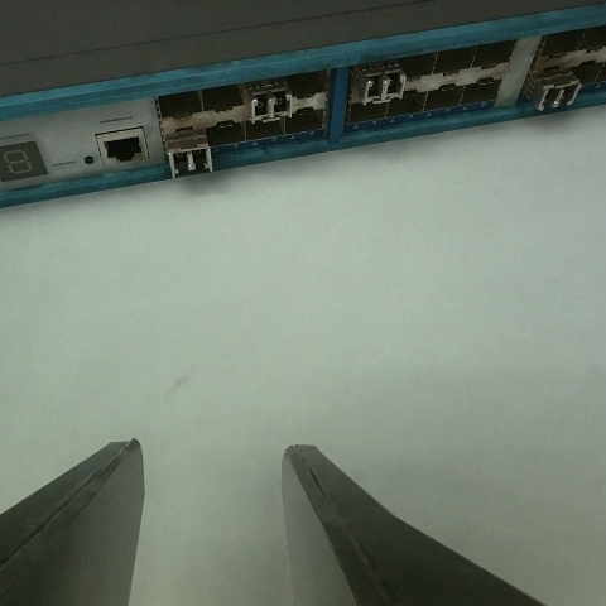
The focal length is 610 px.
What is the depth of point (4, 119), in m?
0.188
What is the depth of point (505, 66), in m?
0.216
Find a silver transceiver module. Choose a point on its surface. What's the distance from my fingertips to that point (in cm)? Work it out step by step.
Where the fingertips would meet: at (211, 439), depth ≈ 10.2 cm
Silver transceiver module: at (190, 147), depth ≈ 20.5 cm
Ahead = object depth - fingertip depth = 20.5 - 10.2 = 10.3 cm
Right of the fingertips ≈ -1.2 cm
Down from the fingertips ≈ -7.5 cm
Straight-line distance = sqrt(ahead^2 + right^2 + down^2) = sqrt(10.3^2 + (-1.2)^2 + (-7.5)^2) = 12.8 cm
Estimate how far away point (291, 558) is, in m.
0.096
